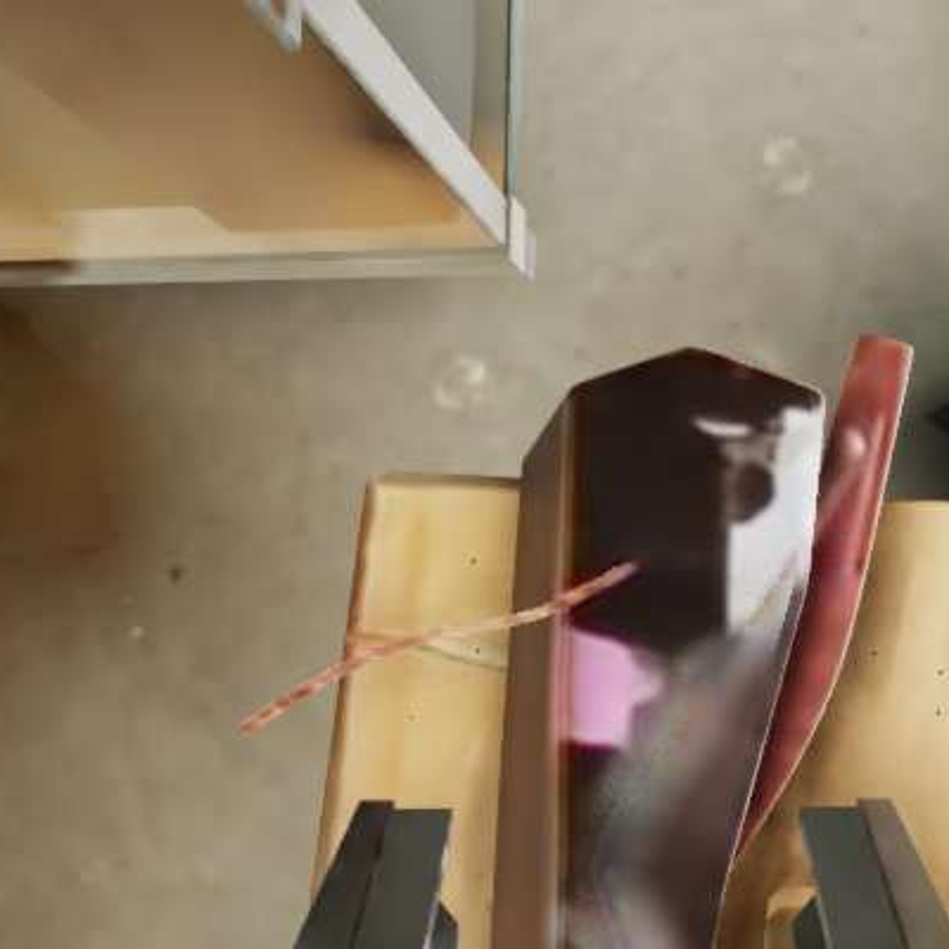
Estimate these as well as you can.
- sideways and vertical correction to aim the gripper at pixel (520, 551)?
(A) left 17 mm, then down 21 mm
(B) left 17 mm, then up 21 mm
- B
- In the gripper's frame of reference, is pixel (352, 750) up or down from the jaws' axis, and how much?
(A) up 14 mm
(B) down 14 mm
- B
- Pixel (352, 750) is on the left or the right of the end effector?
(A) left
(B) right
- A
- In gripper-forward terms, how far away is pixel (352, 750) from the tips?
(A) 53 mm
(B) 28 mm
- A
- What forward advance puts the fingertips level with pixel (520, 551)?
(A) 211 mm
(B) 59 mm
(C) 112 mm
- B
